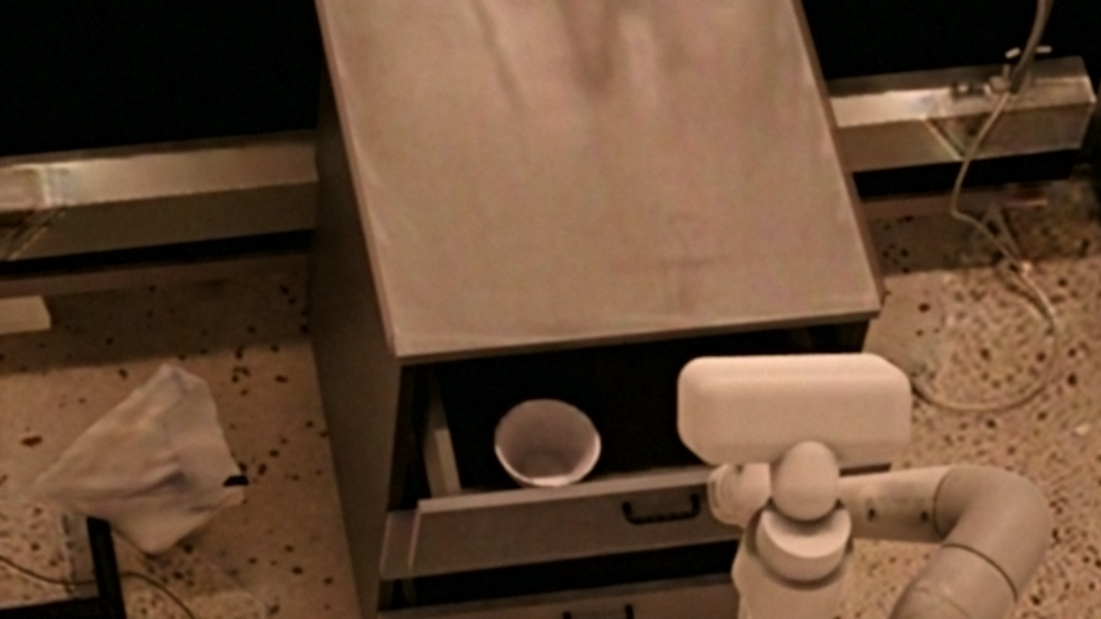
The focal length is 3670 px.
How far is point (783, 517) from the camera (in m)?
3.783
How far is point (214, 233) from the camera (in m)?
5.046
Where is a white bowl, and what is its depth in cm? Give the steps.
Position in the image: (541, 432)
Edge pixels: (496, 448), (599, 437)
Size in pixels = √((599 - 496)² + (448 - 437)²) = 104 px
Real size ≈ 12.9 cm
Depth = focal length × real size / size in pixels = 3670 × 12.9 / 104 = 455.2 cm
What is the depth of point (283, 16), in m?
4.796
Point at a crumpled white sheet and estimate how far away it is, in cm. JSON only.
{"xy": [111, 469], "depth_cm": 498.6}
